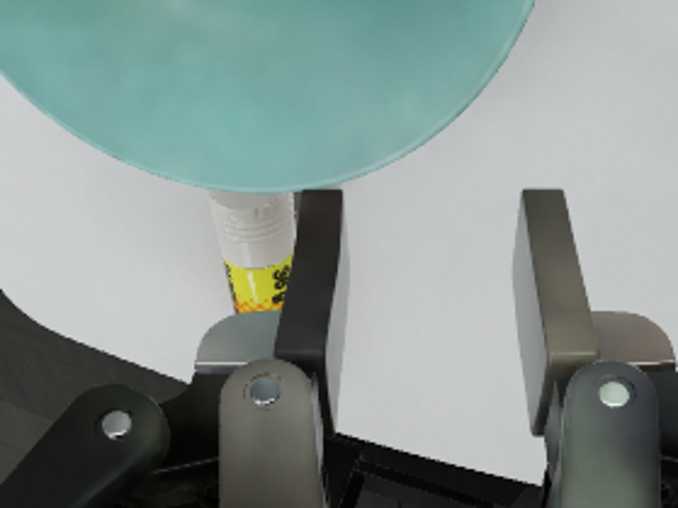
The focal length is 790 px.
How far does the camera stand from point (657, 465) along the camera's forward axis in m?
0.088

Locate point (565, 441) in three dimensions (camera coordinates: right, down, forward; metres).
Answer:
(0.027, 0.023, 0.092)

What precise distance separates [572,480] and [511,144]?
0.579 ft

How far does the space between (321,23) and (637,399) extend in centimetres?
16.2

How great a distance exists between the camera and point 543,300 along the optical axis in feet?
0.363

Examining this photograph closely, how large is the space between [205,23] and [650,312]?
0.190 meters

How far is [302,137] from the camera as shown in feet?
0.688

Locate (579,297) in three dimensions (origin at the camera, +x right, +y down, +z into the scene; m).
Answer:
(0.034, 0.007, 0.110)

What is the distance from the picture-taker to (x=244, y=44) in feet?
0.759

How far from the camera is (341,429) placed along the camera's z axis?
1.324ft

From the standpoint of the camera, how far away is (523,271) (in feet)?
0.417

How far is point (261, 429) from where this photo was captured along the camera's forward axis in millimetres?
96

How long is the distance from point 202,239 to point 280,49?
4.95 inches

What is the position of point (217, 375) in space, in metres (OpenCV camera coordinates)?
(-0.017, 0.017, 0.108)

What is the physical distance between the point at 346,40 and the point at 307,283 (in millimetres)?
122

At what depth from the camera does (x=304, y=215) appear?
12.7cm

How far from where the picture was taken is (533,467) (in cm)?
37.7
